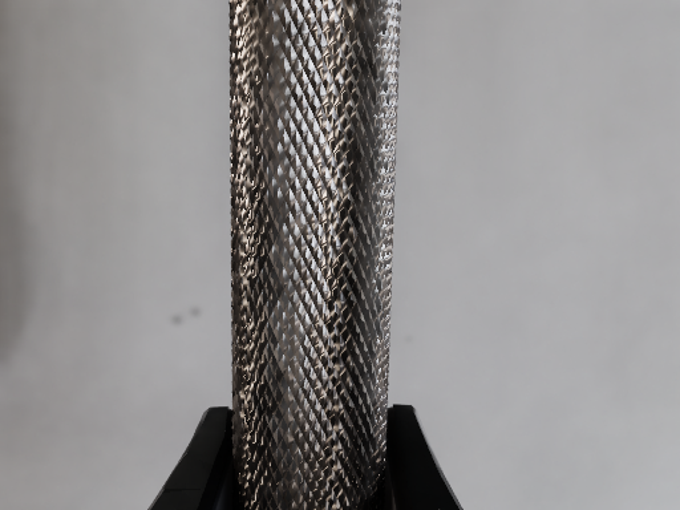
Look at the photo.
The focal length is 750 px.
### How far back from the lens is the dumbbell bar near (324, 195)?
Approx. 10.3 cm.

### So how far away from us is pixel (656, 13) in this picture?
Approx. 17.5 cm.

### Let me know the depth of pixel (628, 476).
Approx. 21.5 cm.

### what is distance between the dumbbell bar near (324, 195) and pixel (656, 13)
Approx. 11.6 cm.

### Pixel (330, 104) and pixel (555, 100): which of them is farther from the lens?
Pixel (555, 100).

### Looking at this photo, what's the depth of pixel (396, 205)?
Approx. 17.9 cm.

